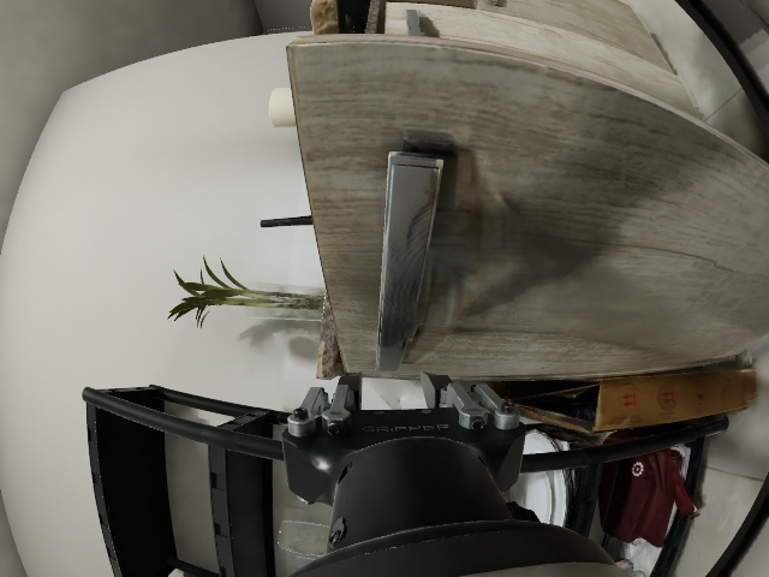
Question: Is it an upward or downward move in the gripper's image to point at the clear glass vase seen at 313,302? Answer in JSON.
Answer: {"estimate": "up"}

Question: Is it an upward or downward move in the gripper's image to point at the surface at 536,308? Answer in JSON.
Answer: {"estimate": "up"}

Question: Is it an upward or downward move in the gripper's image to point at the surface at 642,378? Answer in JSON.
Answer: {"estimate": "down"}

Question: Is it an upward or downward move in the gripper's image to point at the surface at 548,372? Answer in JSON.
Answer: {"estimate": "down"}

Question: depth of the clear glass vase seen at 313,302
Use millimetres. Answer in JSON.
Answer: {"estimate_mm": 637}

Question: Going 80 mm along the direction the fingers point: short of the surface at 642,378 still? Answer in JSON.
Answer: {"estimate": true}

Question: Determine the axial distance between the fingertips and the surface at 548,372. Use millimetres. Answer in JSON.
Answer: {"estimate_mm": 125}

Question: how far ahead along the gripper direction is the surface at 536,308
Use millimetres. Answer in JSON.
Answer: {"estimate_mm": 8}

